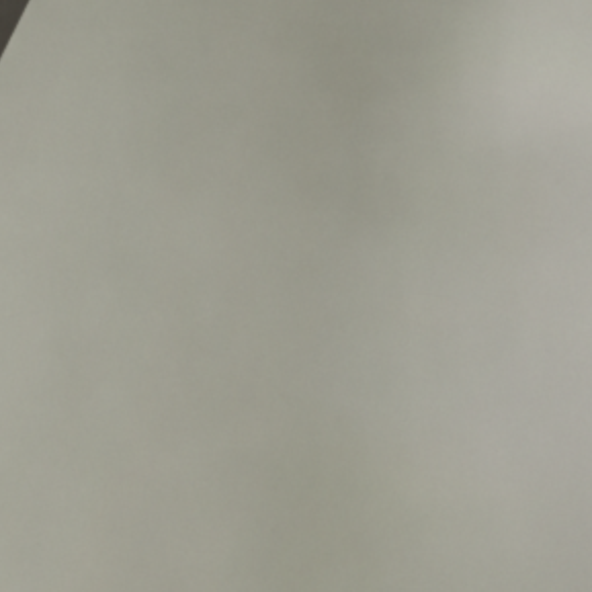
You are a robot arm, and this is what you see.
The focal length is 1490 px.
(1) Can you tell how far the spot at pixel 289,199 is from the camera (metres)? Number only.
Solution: 0.345
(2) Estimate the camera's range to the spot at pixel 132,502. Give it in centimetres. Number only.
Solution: 30.6
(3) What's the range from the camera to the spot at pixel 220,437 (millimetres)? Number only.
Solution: 315
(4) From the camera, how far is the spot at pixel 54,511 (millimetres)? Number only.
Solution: 304
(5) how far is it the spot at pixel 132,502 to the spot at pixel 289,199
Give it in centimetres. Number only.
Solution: 8.1
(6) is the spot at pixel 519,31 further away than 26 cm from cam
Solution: Yep
